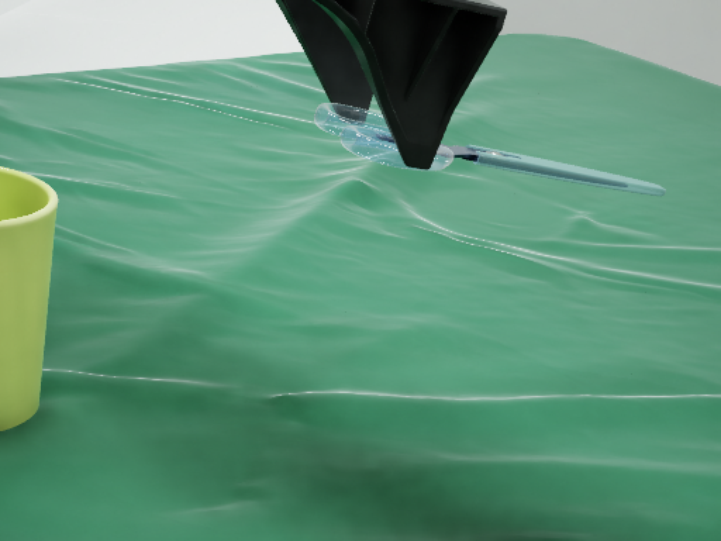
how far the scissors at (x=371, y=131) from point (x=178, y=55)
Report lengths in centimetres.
71.1
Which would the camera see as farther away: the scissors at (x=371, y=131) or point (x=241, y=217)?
point (x=241, y=217)
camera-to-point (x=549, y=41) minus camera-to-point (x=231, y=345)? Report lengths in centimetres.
69.8
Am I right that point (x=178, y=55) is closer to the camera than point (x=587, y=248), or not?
no
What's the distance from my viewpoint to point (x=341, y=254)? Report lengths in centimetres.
116.4
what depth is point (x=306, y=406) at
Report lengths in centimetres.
96.0
